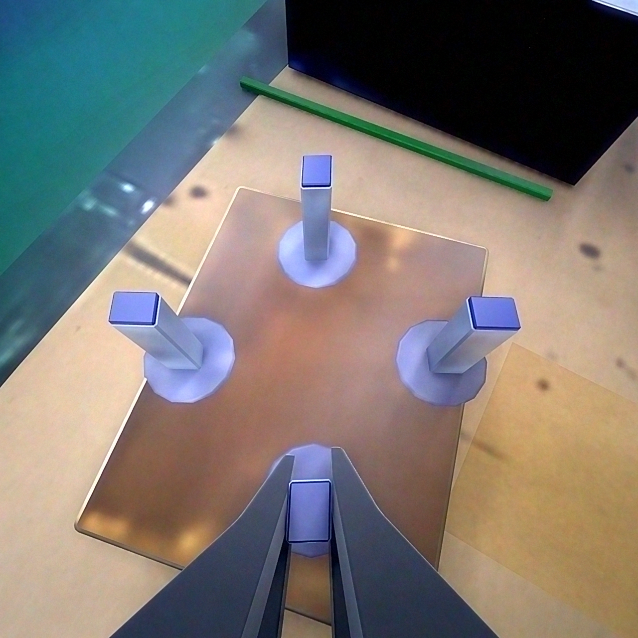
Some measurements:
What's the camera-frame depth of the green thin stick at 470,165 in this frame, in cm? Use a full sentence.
Looking through the camera, the green thin stick at 470,165 is about 21.8 cm away.
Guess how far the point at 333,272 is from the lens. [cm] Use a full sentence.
The camera sees the point at 333,272 at a depth of 15.6 cm.
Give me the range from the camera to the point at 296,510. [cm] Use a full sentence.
In camera coordinates, the point at 296,510 has a depth of 8.3 cm.
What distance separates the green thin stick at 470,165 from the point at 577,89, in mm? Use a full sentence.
distance from the green thin stick at 470,165 to the point at 577,89 is roughly 56 mm
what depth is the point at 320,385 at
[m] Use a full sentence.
The distance from the camera to the point at 320,385 is 0.139 m.
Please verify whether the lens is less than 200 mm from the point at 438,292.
yes
